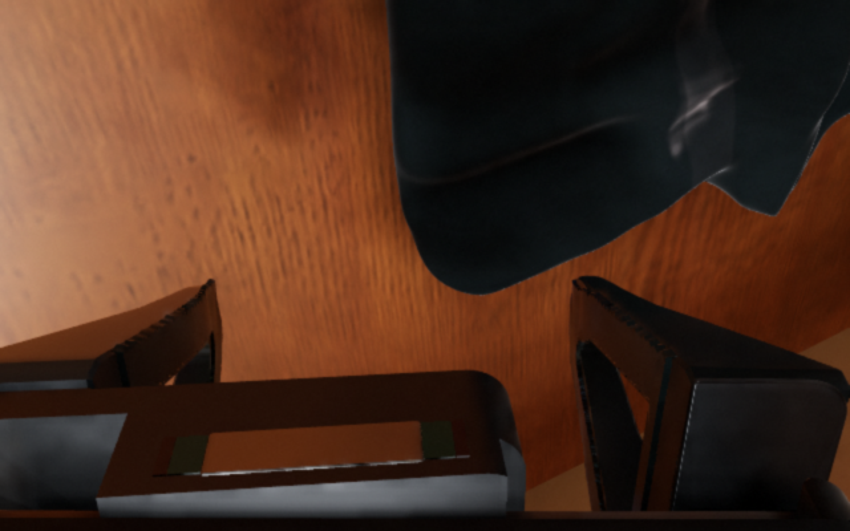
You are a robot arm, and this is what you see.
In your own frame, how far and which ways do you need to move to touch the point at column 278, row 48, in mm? left 29, up 40, forward 47
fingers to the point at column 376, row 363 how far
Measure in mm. 108
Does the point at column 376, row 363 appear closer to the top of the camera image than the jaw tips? no
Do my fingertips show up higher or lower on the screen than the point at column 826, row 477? higher
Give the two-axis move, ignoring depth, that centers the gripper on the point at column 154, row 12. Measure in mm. left 52, up 52
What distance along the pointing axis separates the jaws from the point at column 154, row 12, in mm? 33
